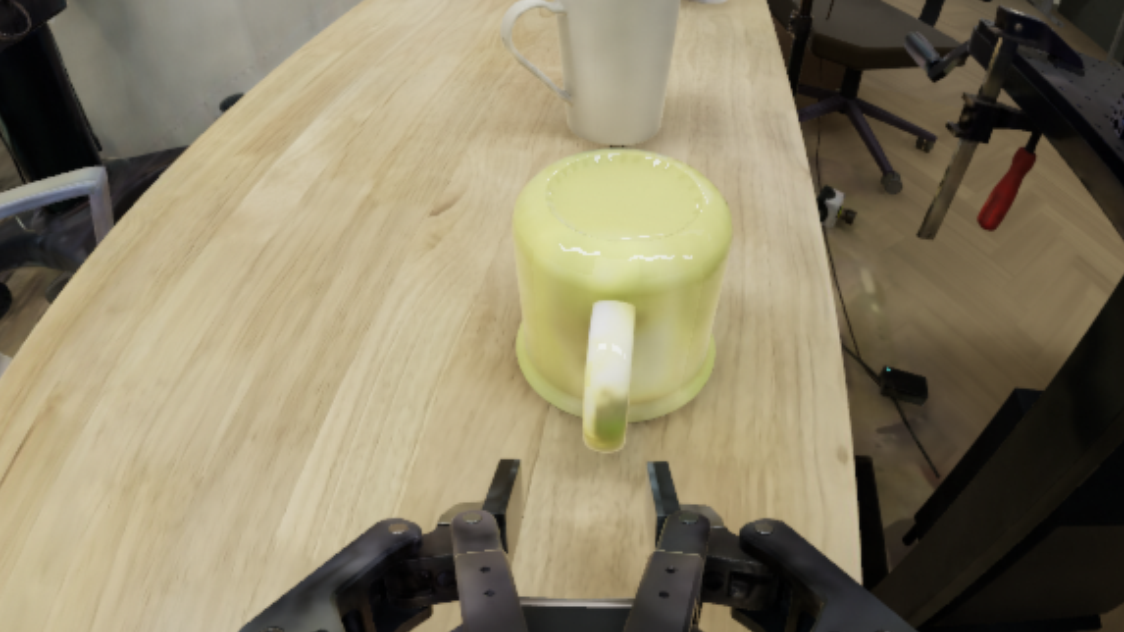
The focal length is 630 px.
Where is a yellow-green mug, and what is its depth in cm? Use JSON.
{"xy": [597, 295], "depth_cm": 21.5}
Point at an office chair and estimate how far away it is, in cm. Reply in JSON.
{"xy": [61, 191], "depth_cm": 52.1}
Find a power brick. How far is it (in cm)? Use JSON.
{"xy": [917, 385], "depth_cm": 111.4}
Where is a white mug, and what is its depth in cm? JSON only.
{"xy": [620, 65], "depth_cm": 35.7}
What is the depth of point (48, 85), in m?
0.922
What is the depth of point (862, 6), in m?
1.500
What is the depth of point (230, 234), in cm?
35.8
